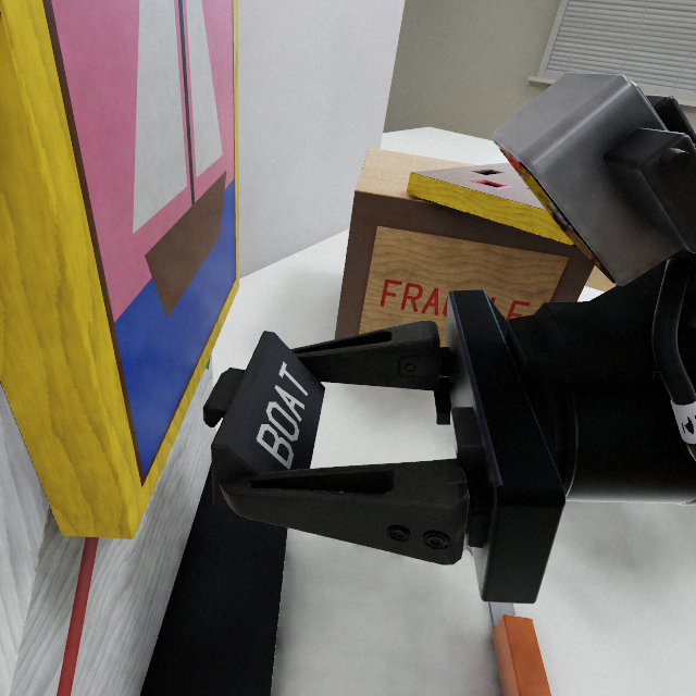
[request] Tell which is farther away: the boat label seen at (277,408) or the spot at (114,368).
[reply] the boat label seen at (277,408)
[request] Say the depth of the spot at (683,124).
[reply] around 9.0 centimetres
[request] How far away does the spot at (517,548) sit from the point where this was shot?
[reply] around 11.0 centimetres
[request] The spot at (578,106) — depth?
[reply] around 8.9 centimetres
